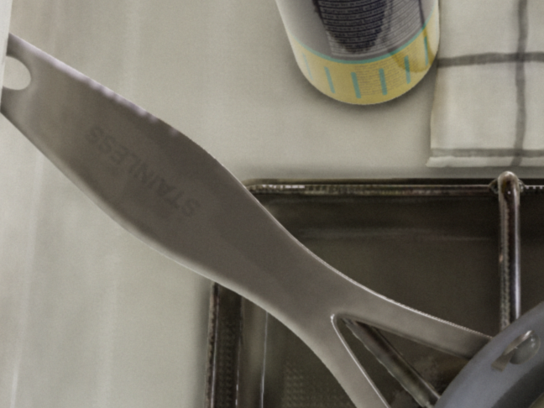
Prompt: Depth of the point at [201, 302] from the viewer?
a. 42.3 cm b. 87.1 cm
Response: a

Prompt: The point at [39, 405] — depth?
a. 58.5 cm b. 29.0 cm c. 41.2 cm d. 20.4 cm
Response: c

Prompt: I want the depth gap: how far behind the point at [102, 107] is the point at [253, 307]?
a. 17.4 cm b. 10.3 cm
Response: b

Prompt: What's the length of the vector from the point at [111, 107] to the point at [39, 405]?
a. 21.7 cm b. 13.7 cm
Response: b

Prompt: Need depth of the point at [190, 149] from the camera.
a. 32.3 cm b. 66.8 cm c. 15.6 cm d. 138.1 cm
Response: a

